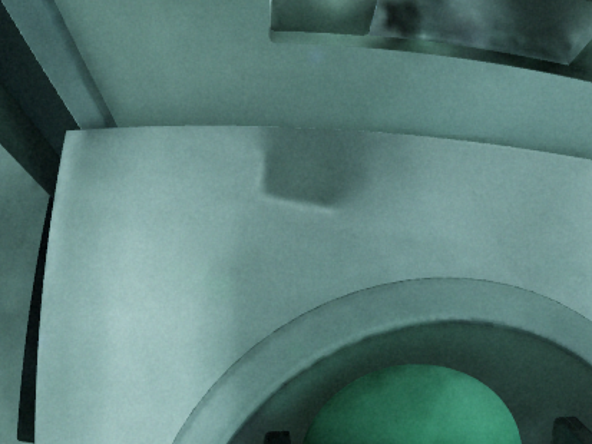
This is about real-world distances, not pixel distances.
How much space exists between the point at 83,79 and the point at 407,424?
11.5 centimetres

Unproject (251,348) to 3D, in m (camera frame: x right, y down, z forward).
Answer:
(-0.011, 0.031, 0.132)

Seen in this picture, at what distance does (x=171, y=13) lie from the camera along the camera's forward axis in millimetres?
112

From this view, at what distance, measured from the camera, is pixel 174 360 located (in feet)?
0.430

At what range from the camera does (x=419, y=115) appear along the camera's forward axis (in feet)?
0.496

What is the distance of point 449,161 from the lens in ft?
0.500

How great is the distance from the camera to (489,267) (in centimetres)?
14.3

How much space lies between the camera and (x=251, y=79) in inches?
5.42

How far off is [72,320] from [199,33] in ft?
0.251

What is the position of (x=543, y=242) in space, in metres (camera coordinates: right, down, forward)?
(0.070, 0.004, 0.146)

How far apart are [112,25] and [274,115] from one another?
5.5cm

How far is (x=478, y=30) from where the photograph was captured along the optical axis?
0.272ft

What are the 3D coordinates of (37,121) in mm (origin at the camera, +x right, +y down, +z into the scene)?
(-204, -88, 409)

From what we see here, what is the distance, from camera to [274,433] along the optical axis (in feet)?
0.469

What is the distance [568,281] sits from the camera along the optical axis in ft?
0.468
